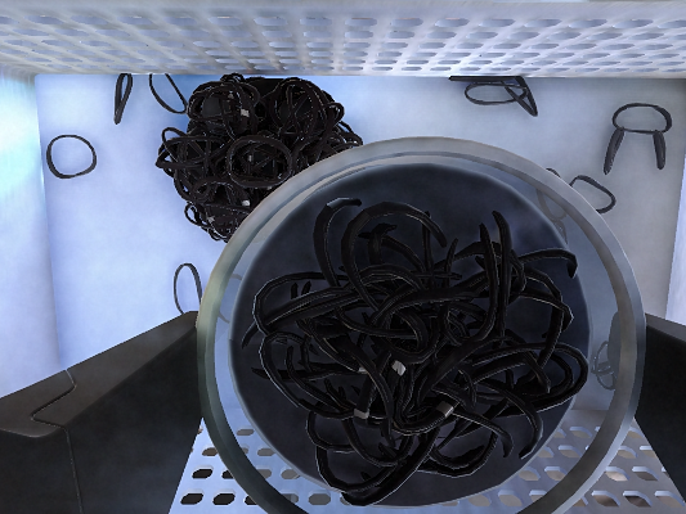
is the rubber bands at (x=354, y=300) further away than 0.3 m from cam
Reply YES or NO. NO
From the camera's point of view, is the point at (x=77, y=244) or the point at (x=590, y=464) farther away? The point at (x=77, y=244)
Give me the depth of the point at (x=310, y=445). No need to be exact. Approx. 0.11 m
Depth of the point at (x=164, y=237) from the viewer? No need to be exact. Approx. 0.24 m
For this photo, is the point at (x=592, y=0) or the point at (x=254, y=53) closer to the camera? The point at (x=592, y=0)
